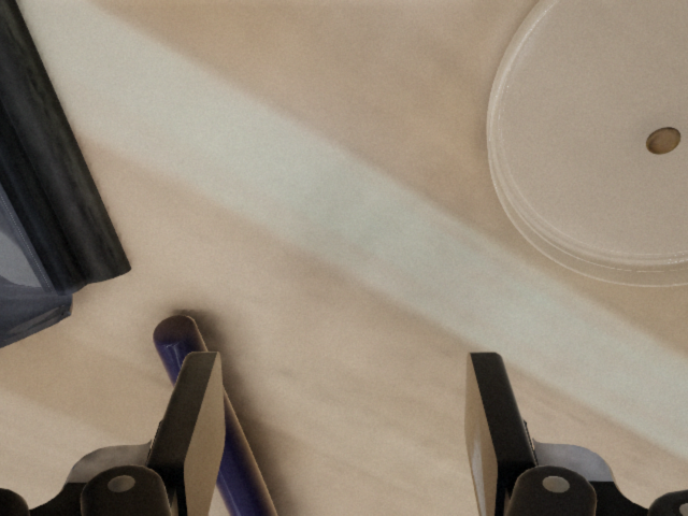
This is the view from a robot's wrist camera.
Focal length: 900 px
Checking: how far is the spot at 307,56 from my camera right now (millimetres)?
169
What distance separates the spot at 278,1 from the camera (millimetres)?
162
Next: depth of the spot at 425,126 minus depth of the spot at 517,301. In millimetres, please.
-28
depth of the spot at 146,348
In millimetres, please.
216
